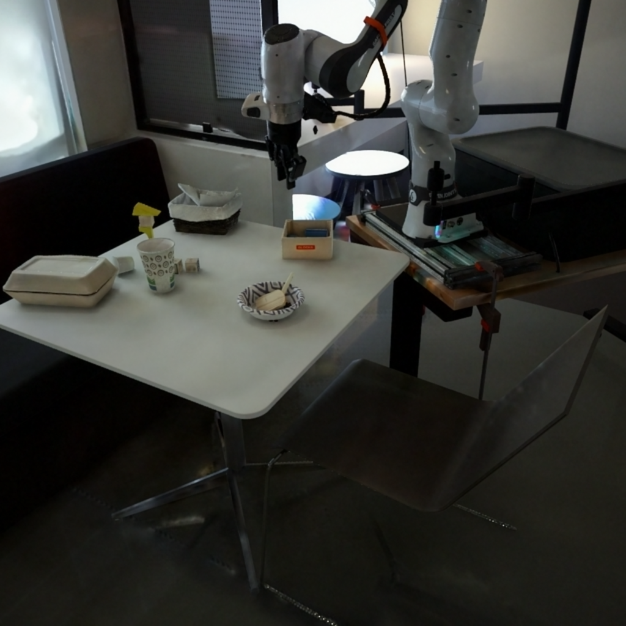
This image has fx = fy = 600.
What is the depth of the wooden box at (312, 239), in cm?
156.9
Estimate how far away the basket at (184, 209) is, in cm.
175.7
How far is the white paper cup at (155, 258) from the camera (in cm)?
145.1
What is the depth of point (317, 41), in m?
1.220
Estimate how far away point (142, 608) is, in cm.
154.6
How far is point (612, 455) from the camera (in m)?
1.968
